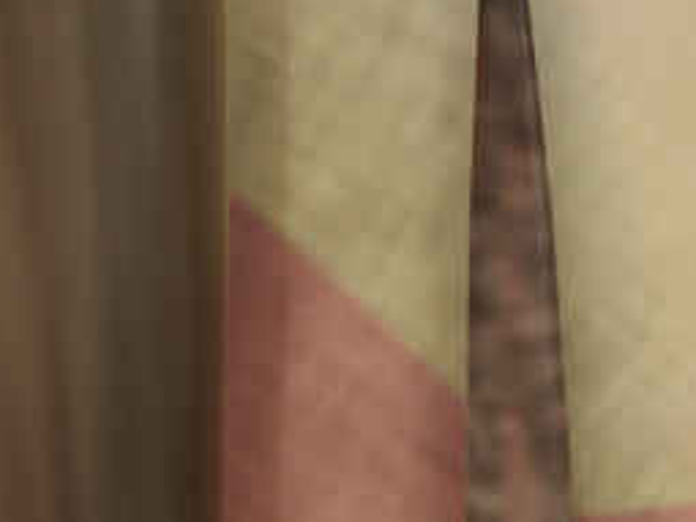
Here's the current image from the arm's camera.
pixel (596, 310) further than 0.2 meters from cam No
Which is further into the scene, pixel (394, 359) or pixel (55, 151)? Pixel (394, 359)
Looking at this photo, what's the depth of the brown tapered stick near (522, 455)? About 0.121 meters
